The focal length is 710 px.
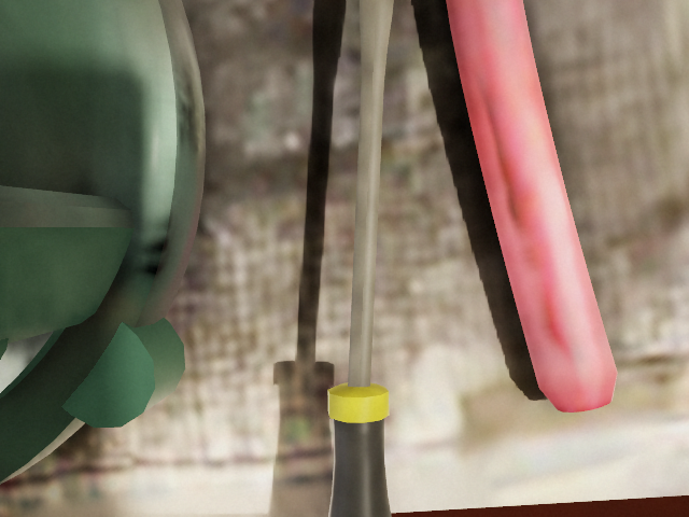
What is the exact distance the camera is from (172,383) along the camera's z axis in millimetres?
107

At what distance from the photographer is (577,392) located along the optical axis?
0.10m

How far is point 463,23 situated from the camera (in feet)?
0.32

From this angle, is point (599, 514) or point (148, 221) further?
point (599, 514)

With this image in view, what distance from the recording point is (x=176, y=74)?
96 mm

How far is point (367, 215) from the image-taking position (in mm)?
93

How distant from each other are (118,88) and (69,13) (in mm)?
12

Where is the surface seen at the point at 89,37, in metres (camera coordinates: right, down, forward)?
(-0.033, -0.029, 0.092)

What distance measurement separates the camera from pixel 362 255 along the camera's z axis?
0.09 m

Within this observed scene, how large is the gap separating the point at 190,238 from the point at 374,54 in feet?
0.13

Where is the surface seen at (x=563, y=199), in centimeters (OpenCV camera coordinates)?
(3.0, -0.8, 9.6)

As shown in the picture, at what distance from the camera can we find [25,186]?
0.309 feet

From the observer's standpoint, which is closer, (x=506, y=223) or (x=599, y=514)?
(x=506, y=223)

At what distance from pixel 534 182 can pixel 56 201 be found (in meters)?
0.06

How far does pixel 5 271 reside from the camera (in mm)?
68

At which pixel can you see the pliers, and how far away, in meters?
[498, 74], 0.095 meters

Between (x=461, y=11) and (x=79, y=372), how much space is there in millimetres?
72

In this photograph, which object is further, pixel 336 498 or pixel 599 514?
pixel 599 514
